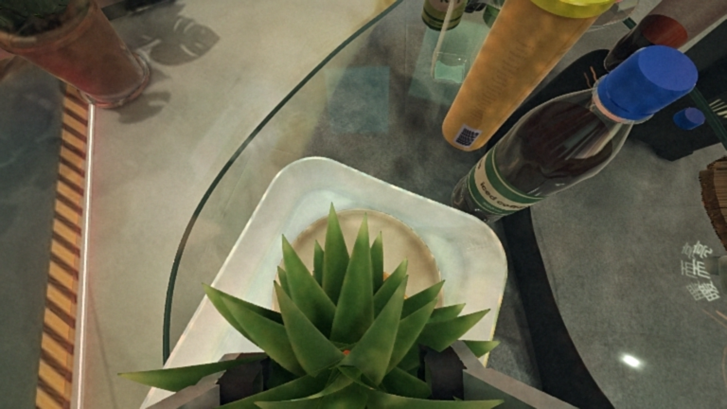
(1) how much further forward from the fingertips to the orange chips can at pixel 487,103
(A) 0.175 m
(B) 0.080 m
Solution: A
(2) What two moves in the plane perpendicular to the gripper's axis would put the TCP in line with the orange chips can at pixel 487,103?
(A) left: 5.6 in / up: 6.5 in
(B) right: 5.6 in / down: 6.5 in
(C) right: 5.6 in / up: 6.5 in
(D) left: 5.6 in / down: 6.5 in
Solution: C
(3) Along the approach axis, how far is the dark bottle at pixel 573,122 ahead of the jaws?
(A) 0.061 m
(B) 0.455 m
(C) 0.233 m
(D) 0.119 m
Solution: A
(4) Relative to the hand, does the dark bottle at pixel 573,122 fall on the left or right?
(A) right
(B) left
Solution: A
